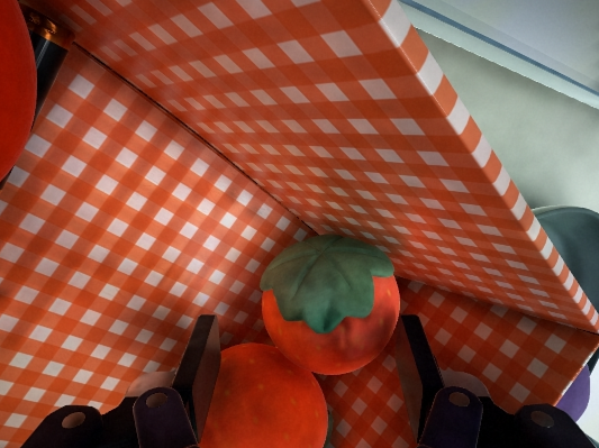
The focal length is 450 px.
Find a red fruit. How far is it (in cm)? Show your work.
Pixel: (309, 312)
Edge pixels: (316, 235), (345, 372)
Size in the image = sqrt((345 - 316)^2 + (372 - 235)^2) = 140 px
Physical size ≈ 5.1 cm
Distance from the camera = focal length * physical size / size in the image = 450 * 5.1 / 140 = 16.4 cm
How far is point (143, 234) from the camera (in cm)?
15.2
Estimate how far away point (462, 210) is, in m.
0.11
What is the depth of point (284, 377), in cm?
16.3
